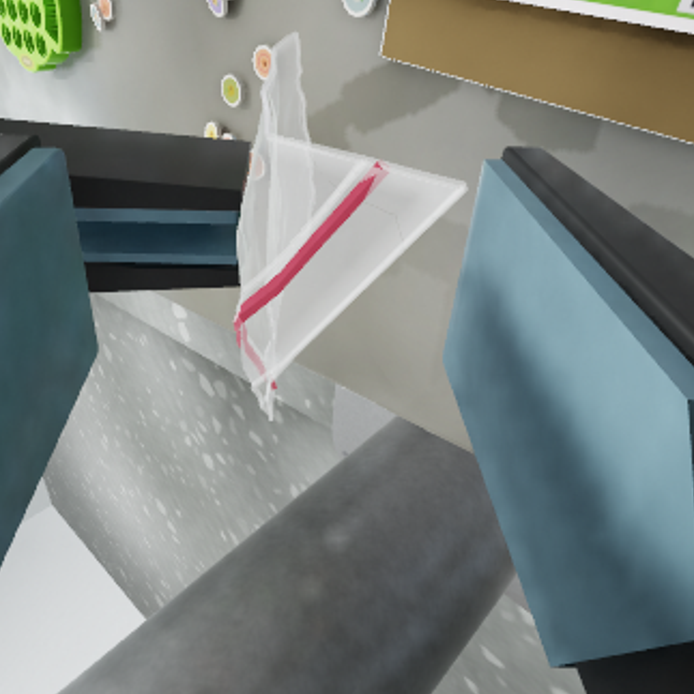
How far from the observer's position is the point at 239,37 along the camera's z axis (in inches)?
11.28

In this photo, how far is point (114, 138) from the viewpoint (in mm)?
114

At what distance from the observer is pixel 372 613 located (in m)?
0.381

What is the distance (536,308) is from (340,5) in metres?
0.242

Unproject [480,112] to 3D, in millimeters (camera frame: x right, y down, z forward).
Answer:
(50, -94, 226)

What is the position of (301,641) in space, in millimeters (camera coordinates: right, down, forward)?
(-31, 165, 355)

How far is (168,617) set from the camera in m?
0.367

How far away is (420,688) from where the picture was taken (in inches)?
15.67

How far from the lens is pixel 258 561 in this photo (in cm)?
39.3

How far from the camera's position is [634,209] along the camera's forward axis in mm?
209

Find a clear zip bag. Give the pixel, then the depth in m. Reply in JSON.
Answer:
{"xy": [331, 215], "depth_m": 0.069}

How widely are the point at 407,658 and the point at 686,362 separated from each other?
1.299ft

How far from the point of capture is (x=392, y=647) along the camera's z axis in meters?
0.381

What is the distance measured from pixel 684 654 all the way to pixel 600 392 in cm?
1.5
